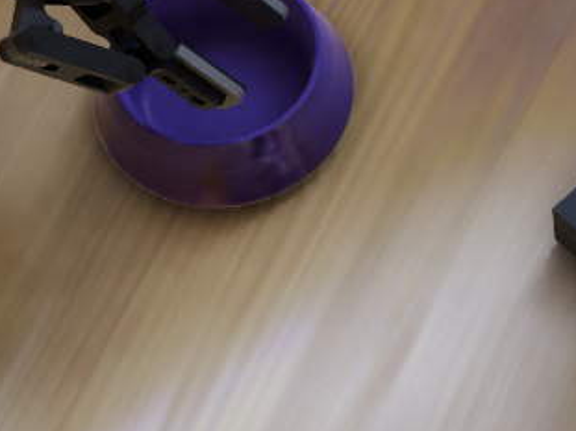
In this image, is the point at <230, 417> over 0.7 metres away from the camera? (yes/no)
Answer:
Yes
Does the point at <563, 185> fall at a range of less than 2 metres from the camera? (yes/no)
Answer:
Yes
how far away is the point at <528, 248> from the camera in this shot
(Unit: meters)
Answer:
1.58 metres
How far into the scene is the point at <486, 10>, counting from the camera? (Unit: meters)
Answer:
1.65 metres
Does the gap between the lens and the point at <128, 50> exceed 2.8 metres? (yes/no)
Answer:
No
